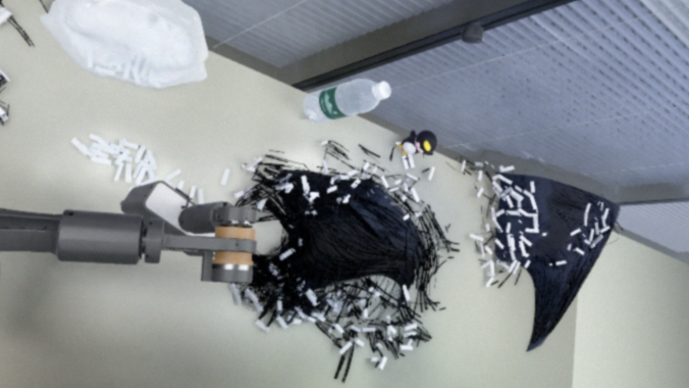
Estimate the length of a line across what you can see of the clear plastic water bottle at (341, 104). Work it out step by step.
Real span ≈ 6.4 cm
Opposite edges: (336, 85), (345, 117)
Apparent span = √((345 - 336)² + (117 - 85)²) = 33 px
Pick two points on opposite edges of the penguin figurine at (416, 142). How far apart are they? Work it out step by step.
Real span ≈ 8.1 cm
Opposite edges: (404, 142), (438, 142)
Apparent span = 438 - 404 = 34 px
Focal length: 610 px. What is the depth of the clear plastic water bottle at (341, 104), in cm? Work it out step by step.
Depth = focal length × real span / apparent span = 610 × 6.4 / 33 = 118.3 cm
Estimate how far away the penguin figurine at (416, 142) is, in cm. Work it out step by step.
Depth = focal length × real span / apparent span = 610 × 8.1 / 34 = 145.3 cm
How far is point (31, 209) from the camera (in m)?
0.923
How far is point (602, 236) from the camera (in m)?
1.848
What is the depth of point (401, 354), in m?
1.386
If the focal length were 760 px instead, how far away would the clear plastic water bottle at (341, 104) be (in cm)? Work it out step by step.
Depth = focal length × real span / apparent span = 760 × 6.4 / 33 = 147.4 cm
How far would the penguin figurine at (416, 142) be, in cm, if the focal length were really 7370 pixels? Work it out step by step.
Depth = focal length × real span / apparent span = 7370 × 8.1 / 34 = 1755.8 cm
